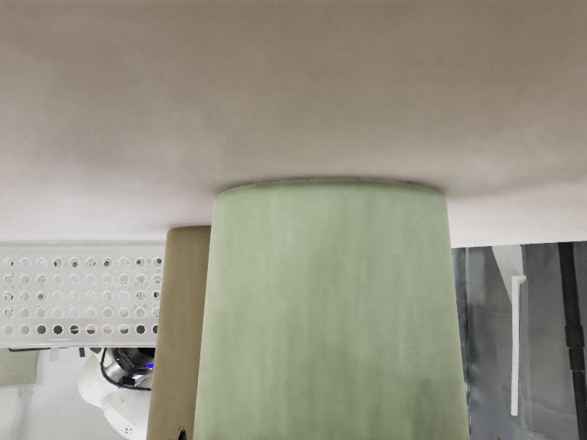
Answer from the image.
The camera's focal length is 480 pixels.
> Determine whether the white plastic basket at pixel <63, 322> is positioned at a distance of less than 500 millimeters from the camera.
yes
> At what distance from the camera does the point at <387, 141> appear? Measure in mm. Just the number.
77
> Could you tell me how far apart the white plastic basket at pixel <63, 322> and the point at <183, 128> really are? Measure in mm. Just the number.
337
> Estimate depth: the point at <117, 124>. Measure in mm. Just the number.
71
